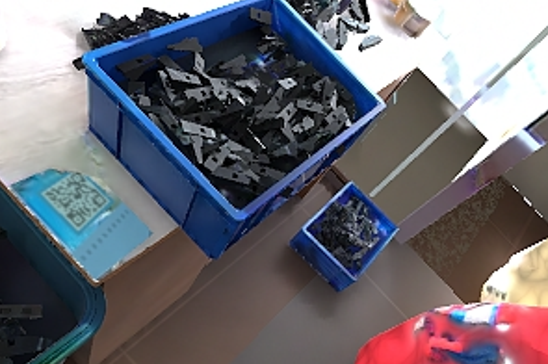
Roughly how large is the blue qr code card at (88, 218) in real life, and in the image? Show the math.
True size ≈ 14.2 cm
Endpoints: (44, 171), (124, 256)
Size in pixels = √((124 − 44)² + (256 − 171)²) = 117 px
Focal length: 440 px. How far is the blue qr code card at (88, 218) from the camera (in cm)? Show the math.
Depth = focal length × true size ÷ size in pixels = 440 × 14.2 ÷ 117 = 53.4 cm
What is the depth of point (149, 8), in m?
0.71
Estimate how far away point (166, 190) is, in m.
0.55
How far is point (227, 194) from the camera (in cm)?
53.9
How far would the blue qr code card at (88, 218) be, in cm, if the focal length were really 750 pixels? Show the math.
Depth = focal length × true size ÷ size in pixels = 750 × 14.2 ÷ 117 = 91.0 cm
